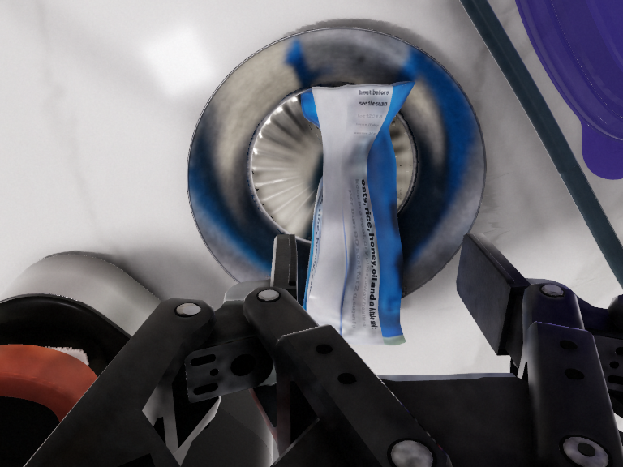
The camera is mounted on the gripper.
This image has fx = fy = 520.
- camera range to the cable near x=509, y=55 (centimetres): 20.2
- camera range to the candy bar near x=358, y=147 (centimetres): 22.6
- camera range to pixel x=169, y=306 (centimetres): 11.7
- camera range to pixel x=350, y=270 (centimetres): 23.7
- camera range to pixel x=441, y=458 (centimetres): 7.2
